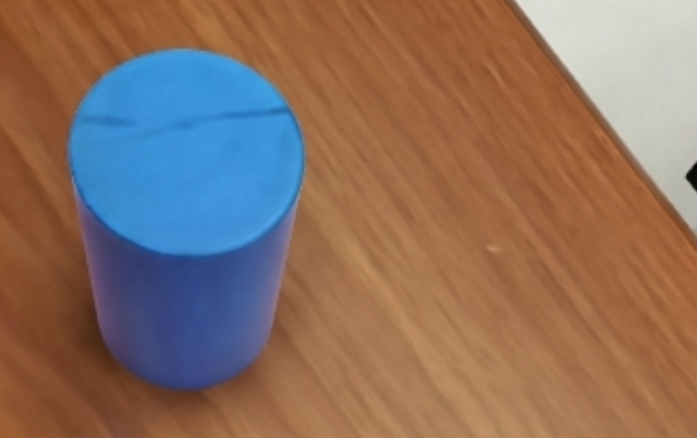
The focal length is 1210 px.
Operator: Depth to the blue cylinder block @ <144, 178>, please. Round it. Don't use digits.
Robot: Six inches
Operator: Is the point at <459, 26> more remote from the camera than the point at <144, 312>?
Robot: Yes
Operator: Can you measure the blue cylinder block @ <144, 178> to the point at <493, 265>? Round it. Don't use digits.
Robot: Three inches
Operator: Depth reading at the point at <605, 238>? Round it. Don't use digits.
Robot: Nine inches
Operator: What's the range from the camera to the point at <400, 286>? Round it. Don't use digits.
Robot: Nine inches
